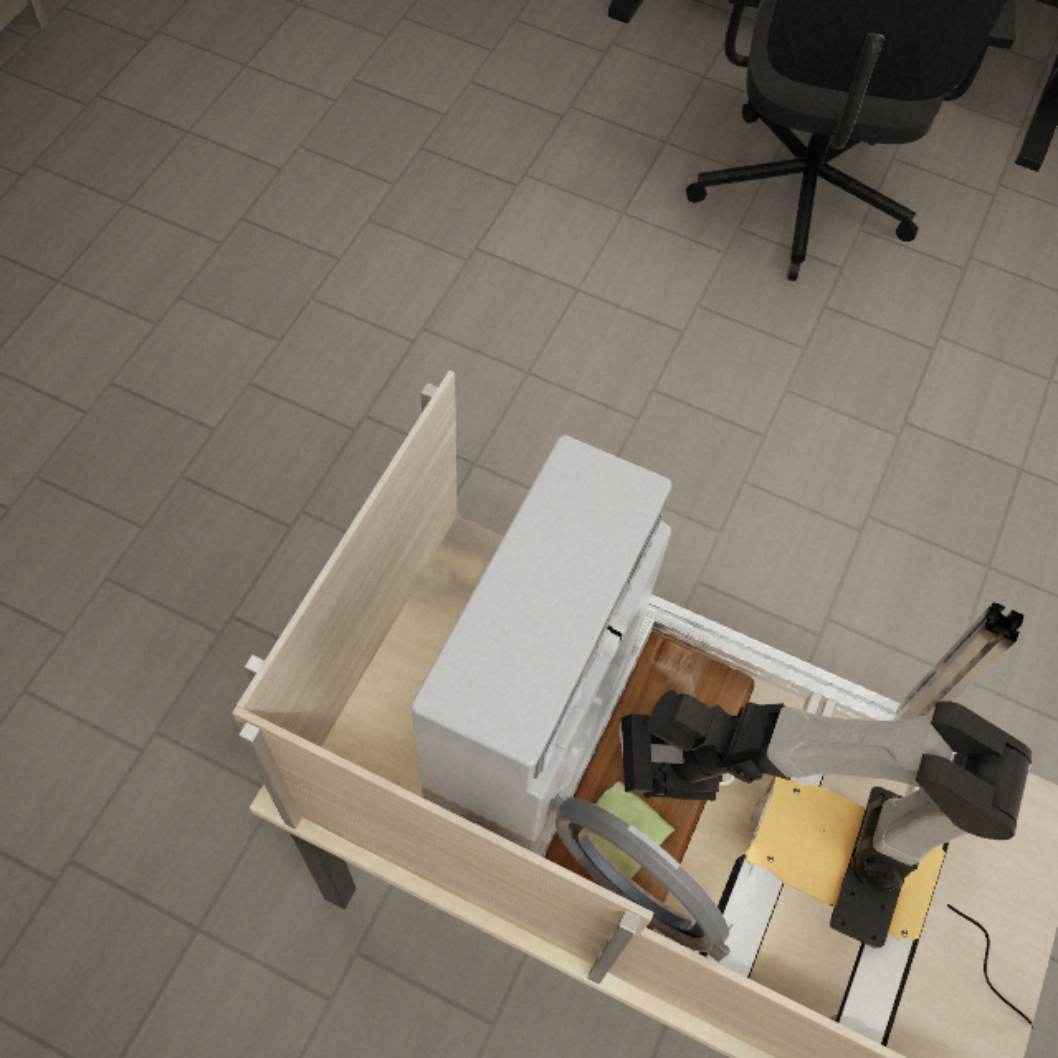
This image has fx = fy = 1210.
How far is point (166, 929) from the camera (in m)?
2.41
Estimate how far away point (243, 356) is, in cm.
306.8
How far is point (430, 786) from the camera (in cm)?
146.2
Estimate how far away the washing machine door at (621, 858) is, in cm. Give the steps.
Real size ≈ 24.9 cm
Edge pixels: (555, 804), (727, 945)
Apparent size = √((727 − 555)² + (945 − 804)²) = 222 px
Depth = focal length × real size / apparent size = 1210 × 24.9 / 222 = 135.7 cm
